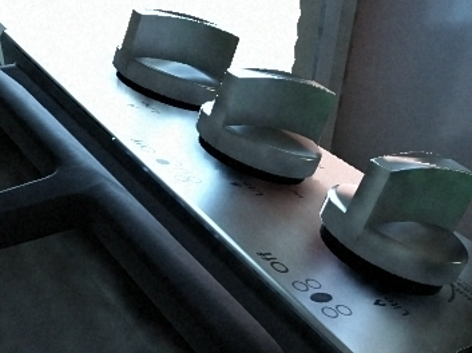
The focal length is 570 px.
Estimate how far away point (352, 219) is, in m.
0.171
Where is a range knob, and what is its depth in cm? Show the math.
Position in the image: (423, 253)
Endpoints: (385, 285), (408, 152)
Size in the image = √((408 − 385)² + (285 − 152)²) = 135 px
Real size ≈ 4.3 cm
Distance = focal length × real size / size in the image = 570 × 4.3 / 135 = 18.2 cm
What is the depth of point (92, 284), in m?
0.173
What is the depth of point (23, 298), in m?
0.193
